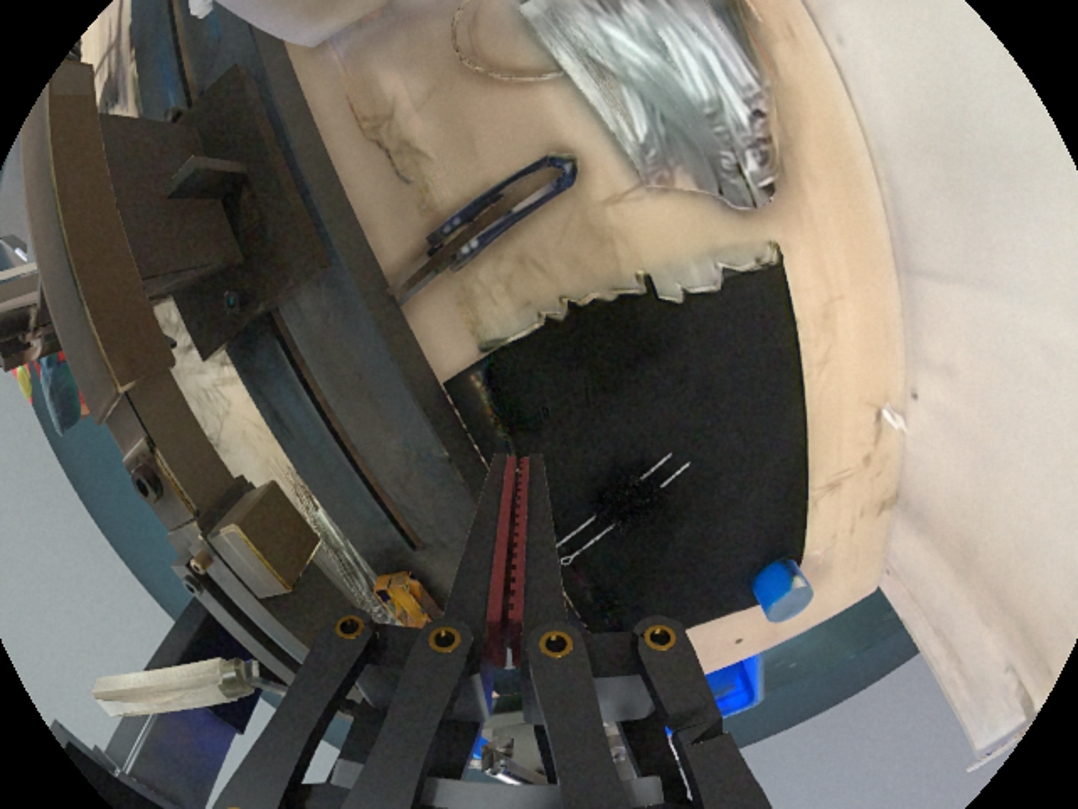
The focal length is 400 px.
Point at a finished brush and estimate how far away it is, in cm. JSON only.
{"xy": [629, 519], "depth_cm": 26.6}
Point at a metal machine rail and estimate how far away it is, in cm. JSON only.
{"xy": [218, 562], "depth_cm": 9.4}
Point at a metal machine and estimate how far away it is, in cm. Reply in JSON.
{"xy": [224, 192], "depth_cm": 14.0}
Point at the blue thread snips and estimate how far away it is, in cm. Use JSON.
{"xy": [573, 169], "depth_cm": 18.7}
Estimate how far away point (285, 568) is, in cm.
10.1
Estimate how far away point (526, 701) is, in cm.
6.6
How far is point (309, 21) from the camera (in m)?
0.12
